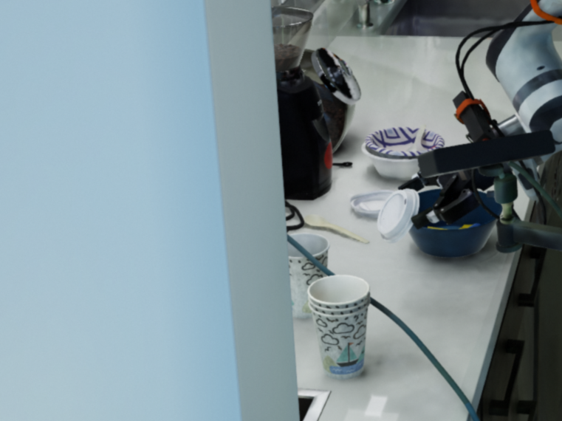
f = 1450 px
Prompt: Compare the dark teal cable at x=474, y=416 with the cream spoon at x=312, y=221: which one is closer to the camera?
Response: The dark teal cable.

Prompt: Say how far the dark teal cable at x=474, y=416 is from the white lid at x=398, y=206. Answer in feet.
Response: Roughly 1.4 feet.

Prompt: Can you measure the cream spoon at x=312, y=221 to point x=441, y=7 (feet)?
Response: Roughly 5.5 feet.

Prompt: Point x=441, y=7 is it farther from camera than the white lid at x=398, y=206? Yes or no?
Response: Yes.

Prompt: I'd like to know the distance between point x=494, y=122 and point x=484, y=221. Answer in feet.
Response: Roughly 1.0 feet.

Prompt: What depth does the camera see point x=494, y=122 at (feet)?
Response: Roughly 7.3 feet.

